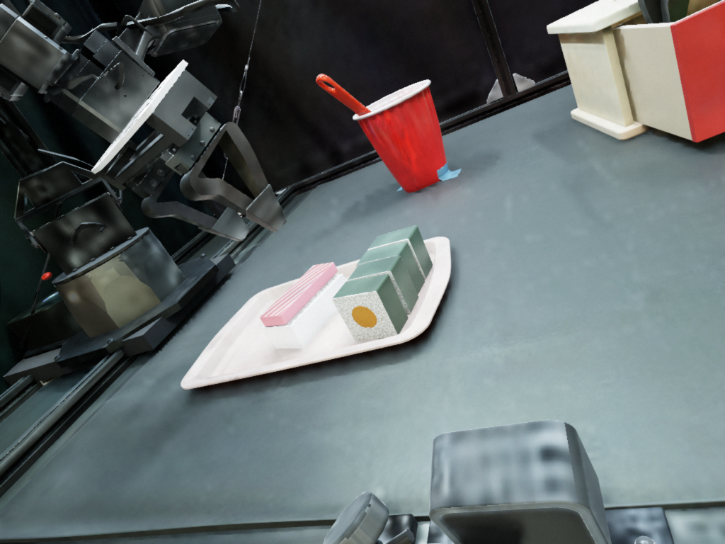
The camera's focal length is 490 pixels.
Q: Distance of the tray near (246,345) relative to the green block near (401,248)?
A: 8.7 centimeters
B: 4.5 centimeters
C: 16.8 centimeters
A: C
Q: Please tell me the depth of the red cup near (416,160) as seen from the camera.
A: 28.5 centimeters
B: 58.5 centimeters
A: B
Q: What is the depth value of the striped block near (323,275)?
A: 39.9 centimeters
B: 72.7 centimeters
A: A
Q: I want the one farther from the camera, the surface at (246,129) or the green block near (401,248).
A: the green block near (401,248)
B: the surface at (246,129)
A: B
Q: The tray near (246,345) further away than the surface at (272,401)?
A: Yes
B: No
A: A
Q: is the surface at (75,432) more distant from the lens than the surface at (37,241)
A: Yes
B: No
A: B
